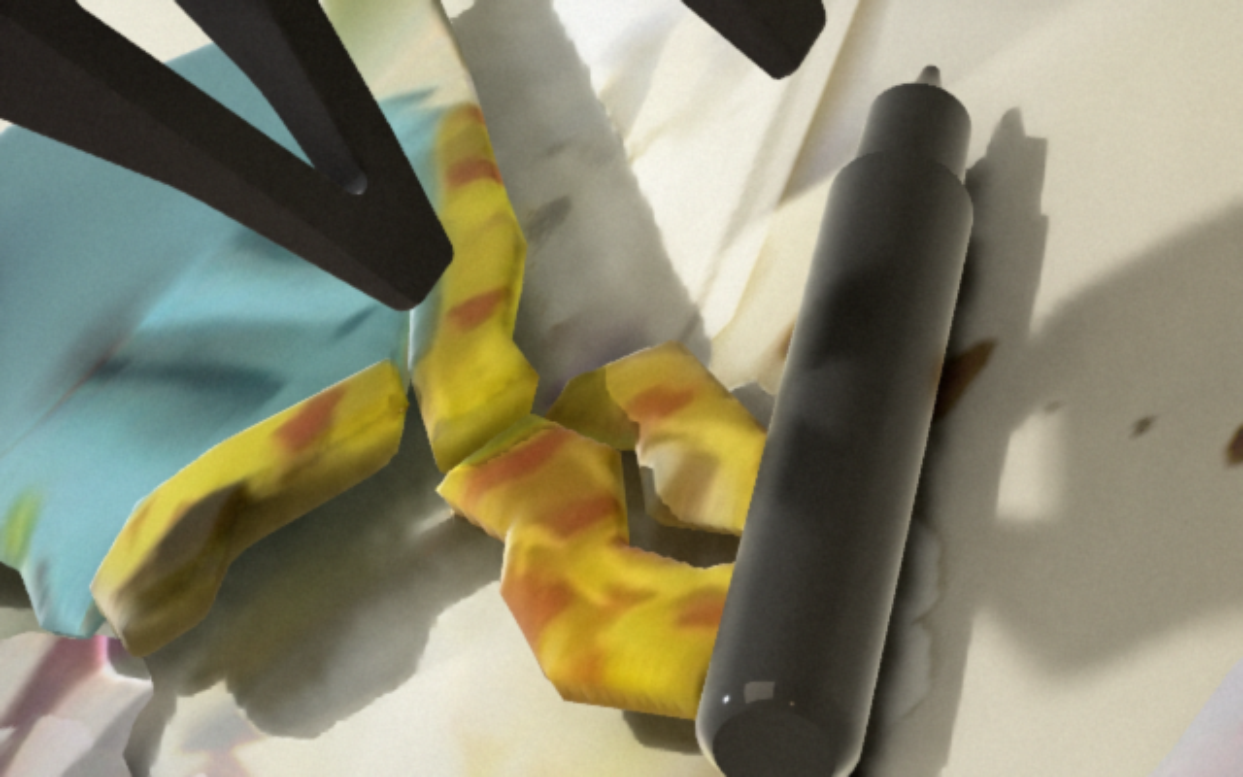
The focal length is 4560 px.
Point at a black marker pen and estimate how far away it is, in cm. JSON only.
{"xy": [853, 393], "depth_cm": 54.6}
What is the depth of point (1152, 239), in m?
0.554
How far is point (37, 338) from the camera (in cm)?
77.1
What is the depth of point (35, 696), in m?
0.704
